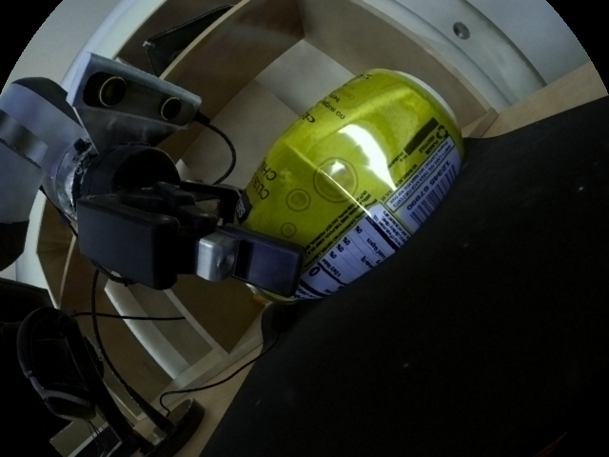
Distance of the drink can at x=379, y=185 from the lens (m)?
Approx. 0.087 m.
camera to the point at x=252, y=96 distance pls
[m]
Approx. 0.519 m.
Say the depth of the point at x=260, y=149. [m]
Approx. 0.528 m.
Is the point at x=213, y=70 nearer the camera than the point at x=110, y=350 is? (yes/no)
Yes.
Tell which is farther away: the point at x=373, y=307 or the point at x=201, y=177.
The point at x=201, y=177.
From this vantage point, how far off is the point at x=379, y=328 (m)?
Approx. 0.126 m.
